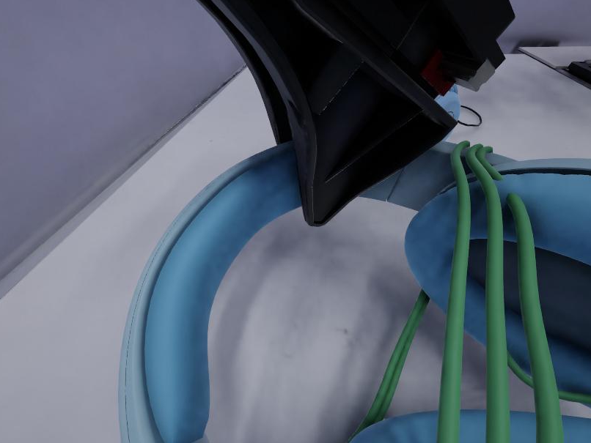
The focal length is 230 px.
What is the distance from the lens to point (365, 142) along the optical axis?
0.353ft

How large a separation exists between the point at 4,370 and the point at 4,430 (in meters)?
0.041

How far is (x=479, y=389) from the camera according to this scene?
0.142 meters

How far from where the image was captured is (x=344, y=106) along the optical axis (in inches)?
3.87

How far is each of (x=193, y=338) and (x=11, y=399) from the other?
169 mm

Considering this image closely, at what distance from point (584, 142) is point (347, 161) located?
0.447 m

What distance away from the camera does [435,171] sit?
0.434ft

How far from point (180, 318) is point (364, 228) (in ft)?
0.657

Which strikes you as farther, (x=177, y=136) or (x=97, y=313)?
(x=177, y=136)

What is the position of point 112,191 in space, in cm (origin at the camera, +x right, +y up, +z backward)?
(-25.2, 3.7, -27.8)

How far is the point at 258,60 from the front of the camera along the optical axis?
103 mm

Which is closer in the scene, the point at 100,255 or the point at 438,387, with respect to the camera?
the point at 438,387

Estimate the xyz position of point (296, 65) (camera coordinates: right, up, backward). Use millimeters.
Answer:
(-1, 48, -79)

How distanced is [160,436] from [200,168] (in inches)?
11.85

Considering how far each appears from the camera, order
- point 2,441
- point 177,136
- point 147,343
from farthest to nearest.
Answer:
point 177,136
point 2,441
point 147,343

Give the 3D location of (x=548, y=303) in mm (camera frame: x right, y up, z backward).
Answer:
(102, -36, -106)

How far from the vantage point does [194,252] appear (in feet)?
0.264

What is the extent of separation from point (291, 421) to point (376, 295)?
107 mm

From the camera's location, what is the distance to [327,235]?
8.91 inches

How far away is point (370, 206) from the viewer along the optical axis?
0.261 m

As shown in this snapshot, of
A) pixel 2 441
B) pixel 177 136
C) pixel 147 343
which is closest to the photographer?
pixel 147 343

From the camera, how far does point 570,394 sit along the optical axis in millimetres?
96

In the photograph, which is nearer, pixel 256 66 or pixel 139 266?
pixel 256 66
